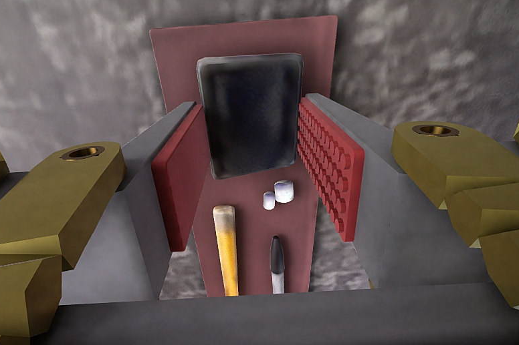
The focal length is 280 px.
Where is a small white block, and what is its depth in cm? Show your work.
Position in the image: (283, 195)
Endpoints: (263, 200), (292, 187)
Size in the image = sqrt((292 - 263)**2 + (200 - 187)**2) = 32 px
Actual size ~ 1.6 cm
Depth = focal length * actual size / size in the image = 280 * 1.6 / 32 = 14.0 cm
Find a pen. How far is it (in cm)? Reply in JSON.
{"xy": [276, 255], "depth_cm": 15.8}
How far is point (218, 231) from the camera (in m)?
0.148
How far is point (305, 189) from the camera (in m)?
0.143
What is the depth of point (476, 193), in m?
0.026
